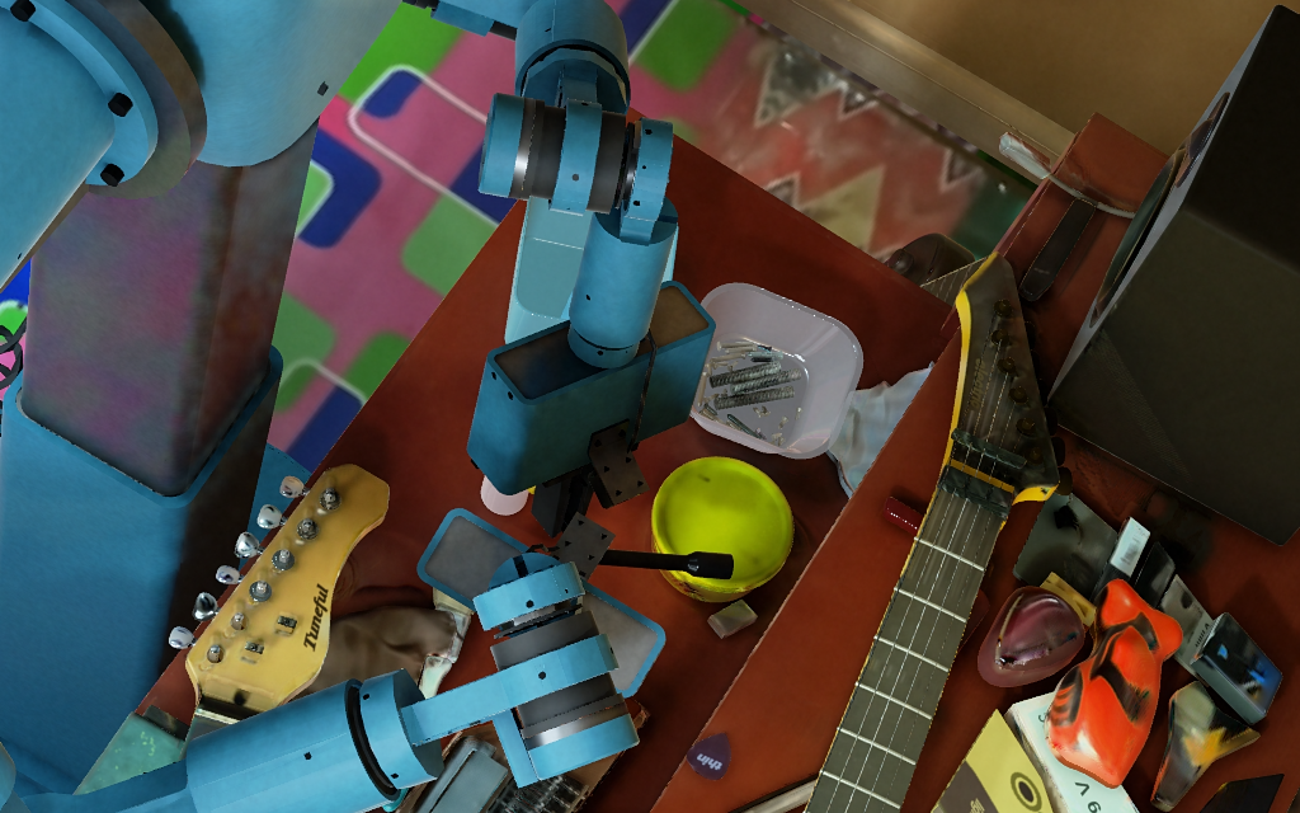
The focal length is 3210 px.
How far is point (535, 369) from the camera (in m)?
1.858
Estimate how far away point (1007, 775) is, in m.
1.790
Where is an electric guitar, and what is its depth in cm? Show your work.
Pixel: (271, 657)
Edges: (215, 574), (326, 652)
Size in pixels = sqrt((326 - 215)^2 + (652 - 574)^2) = 136 px
Real size: about 8.9 cm
Distance from the camera = focal length * real size / size in pixels = 3210 * 8.9 / 136 = 210.1 cm
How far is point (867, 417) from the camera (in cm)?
220.6
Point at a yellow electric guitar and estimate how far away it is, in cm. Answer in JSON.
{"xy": [1003, 432], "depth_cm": 185.4}
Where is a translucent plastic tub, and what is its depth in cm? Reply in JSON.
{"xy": [783, 324], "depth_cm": 220.5}
